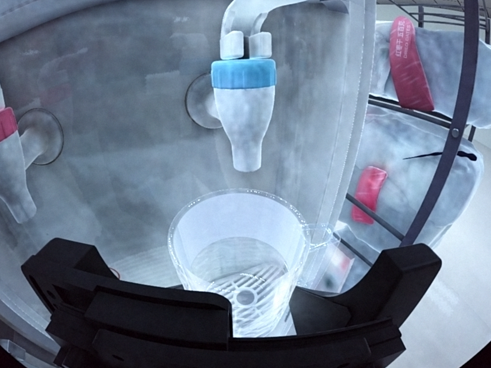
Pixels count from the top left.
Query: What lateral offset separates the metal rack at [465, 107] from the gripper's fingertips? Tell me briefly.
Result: From here, 245mm right.
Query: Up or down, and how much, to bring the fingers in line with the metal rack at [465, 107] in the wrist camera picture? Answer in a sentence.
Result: Offset is 150mm up.
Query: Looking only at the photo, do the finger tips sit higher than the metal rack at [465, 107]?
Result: No.
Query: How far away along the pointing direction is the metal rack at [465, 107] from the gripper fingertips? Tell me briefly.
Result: Close to 51mm.
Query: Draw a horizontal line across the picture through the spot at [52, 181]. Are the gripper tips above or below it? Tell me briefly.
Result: In the picture, the gripper tips are below the spot at [52, 181].
